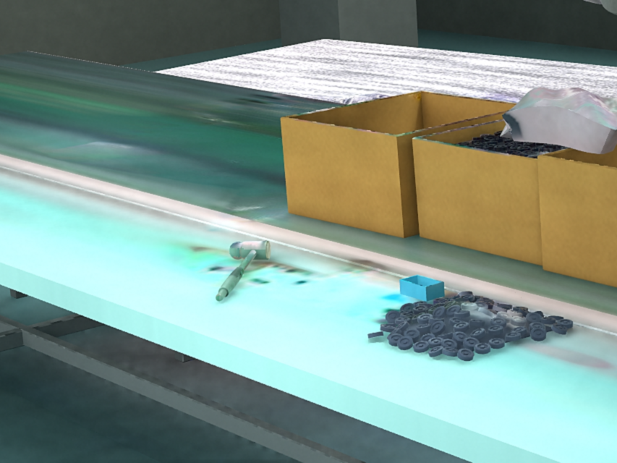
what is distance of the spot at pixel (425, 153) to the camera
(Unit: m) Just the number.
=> 3.05
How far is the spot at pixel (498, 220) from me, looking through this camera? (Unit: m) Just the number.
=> 2.95
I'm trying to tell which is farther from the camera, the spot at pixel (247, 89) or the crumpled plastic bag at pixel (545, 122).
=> spot at pixel (247, 89)
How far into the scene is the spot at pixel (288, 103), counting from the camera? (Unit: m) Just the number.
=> 4.43
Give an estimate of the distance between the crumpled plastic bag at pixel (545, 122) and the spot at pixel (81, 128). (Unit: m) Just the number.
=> 1.65
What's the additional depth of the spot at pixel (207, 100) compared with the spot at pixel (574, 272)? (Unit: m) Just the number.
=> 1.71
